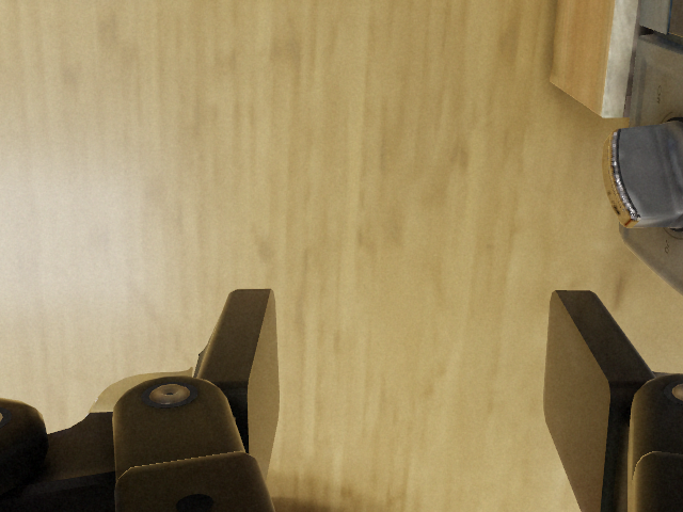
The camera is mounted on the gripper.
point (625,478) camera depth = 10.5 centimeters.
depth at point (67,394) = 43.6 centimeters.
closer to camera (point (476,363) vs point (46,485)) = Point (46,485).
